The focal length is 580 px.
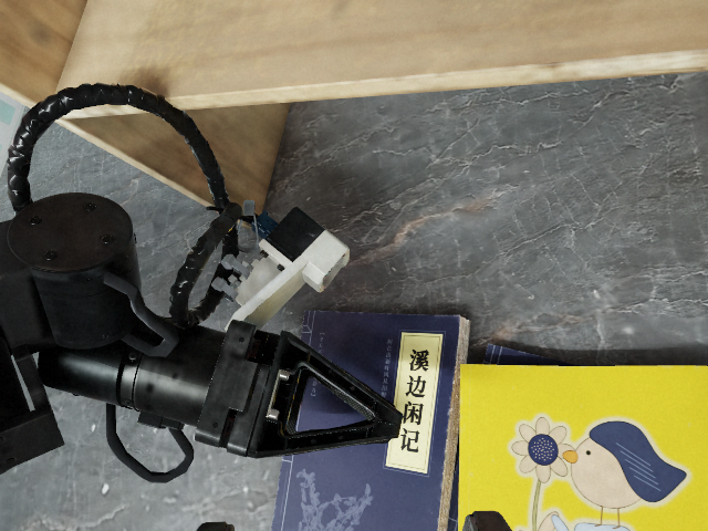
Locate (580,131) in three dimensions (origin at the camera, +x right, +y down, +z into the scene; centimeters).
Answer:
(16.2, -9.6, 41.3)

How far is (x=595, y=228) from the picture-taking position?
0.388m

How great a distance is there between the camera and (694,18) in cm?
18.3

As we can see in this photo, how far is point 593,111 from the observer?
413 millimetres

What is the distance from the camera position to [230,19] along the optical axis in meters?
0.291

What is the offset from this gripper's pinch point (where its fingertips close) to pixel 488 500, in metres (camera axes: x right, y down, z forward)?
(0.082, 0.095, 0.252)

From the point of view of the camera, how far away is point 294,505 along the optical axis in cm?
41.6

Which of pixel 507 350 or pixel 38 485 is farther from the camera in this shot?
pixel 38 485

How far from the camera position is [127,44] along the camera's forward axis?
32.7 centimetres

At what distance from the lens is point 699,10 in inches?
7.21

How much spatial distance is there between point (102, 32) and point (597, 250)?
0.339 metres

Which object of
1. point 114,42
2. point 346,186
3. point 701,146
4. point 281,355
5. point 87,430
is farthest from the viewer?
point 87,430

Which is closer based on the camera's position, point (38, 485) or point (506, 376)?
point (506, 376)

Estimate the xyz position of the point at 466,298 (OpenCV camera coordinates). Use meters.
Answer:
(0.081, 0.023, 0.415)

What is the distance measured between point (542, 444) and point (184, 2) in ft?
1.061

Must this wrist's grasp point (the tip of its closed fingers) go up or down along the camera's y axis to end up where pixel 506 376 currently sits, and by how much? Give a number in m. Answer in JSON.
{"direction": "down", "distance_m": 0.023}

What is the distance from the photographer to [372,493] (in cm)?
38.8

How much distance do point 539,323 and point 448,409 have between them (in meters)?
0.084

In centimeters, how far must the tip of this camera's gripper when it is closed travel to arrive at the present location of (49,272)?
22.0

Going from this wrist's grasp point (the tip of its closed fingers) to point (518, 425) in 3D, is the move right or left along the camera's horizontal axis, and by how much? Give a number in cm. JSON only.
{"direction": "right", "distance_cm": 10.1}

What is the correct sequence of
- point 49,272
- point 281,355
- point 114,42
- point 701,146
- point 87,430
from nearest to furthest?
1. point 49,272
2. point 281,355
3. point 114,42
4. point 701,146
5. point 87,430

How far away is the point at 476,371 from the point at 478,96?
221 mm

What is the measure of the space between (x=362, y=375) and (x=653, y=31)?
0.961 ft

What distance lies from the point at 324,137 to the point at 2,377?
0.318 m

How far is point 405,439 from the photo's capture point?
0.387 metres

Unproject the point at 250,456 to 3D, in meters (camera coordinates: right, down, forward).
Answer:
(-0.052, 0.096, 0.290)

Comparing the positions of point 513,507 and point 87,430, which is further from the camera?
point 87,430
